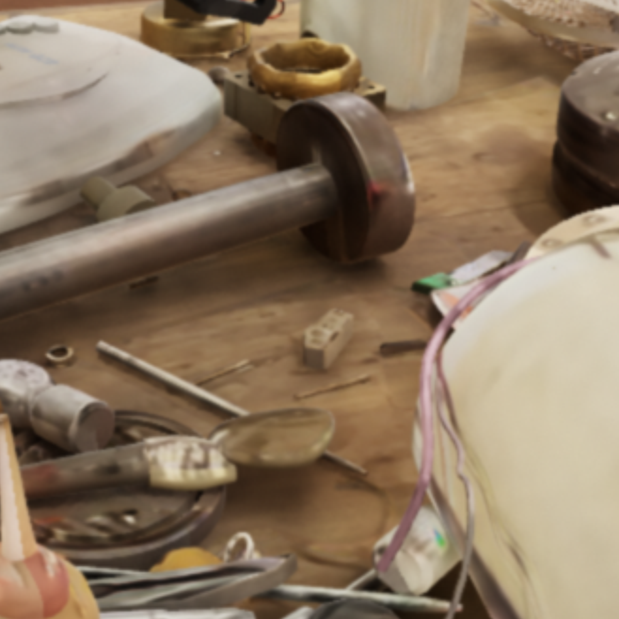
Prompt: the depth at the wooden handled hammer seen at (72, 411)? (Unit: millimeters) Just the number.
Response: 477

Prompt: In terms of depth, which comes first from the camera: pixel (352, 495) or pixel (589, 179)?
Response: pixel (352, 495)

Prompt: camera to pixel (497, 330) distance pls
(Unit: millimeters) Just the number.
Response: 409

Prompt: what is distance of pixel (480, 19) to the camera
(Unit: millimeters) Just the number.
Response: 993

Prompt: quick q: pixel (315, 206) farther from cam than pixel (187, 520)? (Y/N)
Response: Y

Prompt: At what distance from the camera does pixel (478, 236) appear? (Unit: millimeters) Just the number.
Response: 685

Prompt: How far are the wooden handled hammer seen at (72, 411) and pixel (478, 236) from each other? (Unit: millimeters) Just the number.
Response: 283

